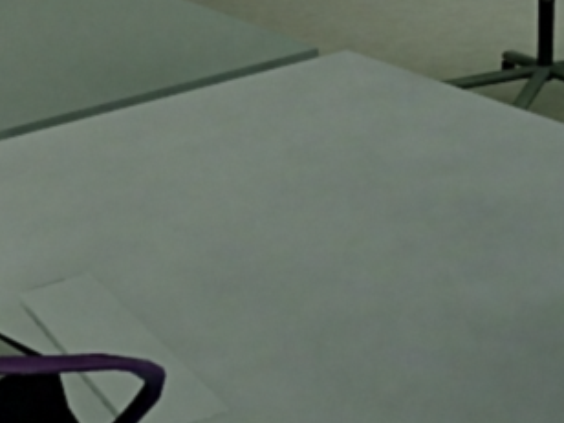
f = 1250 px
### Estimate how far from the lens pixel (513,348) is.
About 0.99 m.

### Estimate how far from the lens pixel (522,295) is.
About 1.07 m.

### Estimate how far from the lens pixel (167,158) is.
About 1.45 m.

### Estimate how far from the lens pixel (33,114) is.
About 1.62 m.

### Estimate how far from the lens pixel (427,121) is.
About 1.48 m.

